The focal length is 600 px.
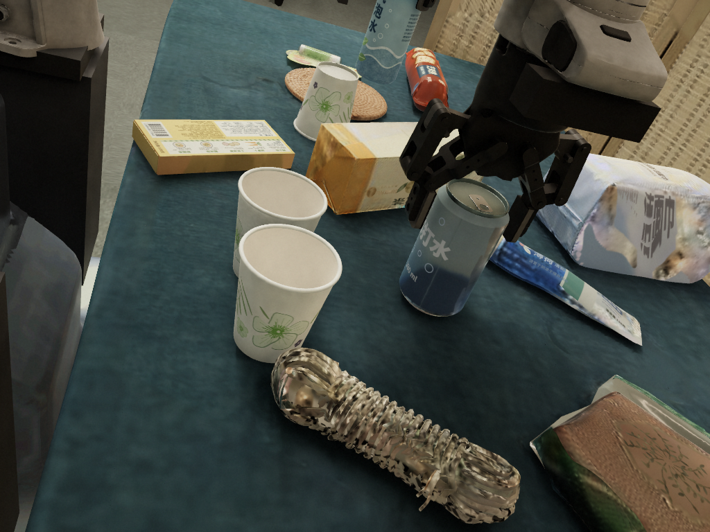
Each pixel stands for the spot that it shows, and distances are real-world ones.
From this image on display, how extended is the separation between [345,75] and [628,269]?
1.365 ft

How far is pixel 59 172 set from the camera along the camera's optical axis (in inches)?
30.69

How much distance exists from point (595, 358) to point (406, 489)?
0.883ft

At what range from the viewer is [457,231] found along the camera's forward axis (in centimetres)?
48.6

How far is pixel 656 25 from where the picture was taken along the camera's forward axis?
124.4cm

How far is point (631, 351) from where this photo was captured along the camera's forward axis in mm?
595

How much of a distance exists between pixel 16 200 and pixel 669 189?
812 millimetres

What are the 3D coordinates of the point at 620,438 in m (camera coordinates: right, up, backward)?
(0.196, -0.128, -0.442)

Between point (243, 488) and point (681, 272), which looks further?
point (681, 272)

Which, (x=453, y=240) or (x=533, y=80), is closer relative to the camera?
(x=533, y=80)

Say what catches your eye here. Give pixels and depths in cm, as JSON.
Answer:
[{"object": "yellow flat box", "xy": [253, 149], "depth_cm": 64.1}, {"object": "white paper cup", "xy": [286, 272], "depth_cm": 46.1}, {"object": "red biscuit pack", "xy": [419, 64], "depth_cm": 97.7}, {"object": "blue can", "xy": [442, 289], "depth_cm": 51.7}]

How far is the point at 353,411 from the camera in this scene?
1.247ft

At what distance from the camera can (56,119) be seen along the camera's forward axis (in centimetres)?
73.4

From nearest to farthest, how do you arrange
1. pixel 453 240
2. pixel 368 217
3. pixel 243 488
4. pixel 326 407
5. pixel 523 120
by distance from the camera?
pixel 243 488, pixel 326 407, pixel 523 120, pixel 453 240, pixel 368 217

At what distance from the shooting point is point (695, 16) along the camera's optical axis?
3.976 ft

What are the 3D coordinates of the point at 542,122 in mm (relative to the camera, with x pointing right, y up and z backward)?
(132, 101, -420)

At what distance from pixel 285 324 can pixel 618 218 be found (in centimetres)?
44.0

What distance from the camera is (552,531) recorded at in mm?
400
